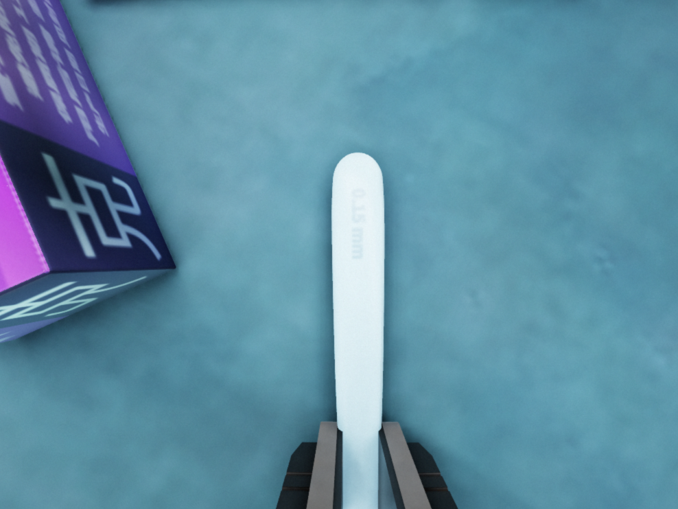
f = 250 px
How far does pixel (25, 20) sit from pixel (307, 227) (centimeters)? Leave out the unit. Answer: 9.4
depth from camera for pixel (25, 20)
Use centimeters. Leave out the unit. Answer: 7.1
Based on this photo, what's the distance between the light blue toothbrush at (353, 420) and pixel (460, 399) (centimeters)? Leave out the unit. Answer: 4.0
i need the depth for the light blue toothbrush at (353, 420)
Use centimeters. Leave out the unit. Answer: 6.9
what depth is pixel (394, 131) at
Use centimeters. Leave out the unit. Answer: 8.8
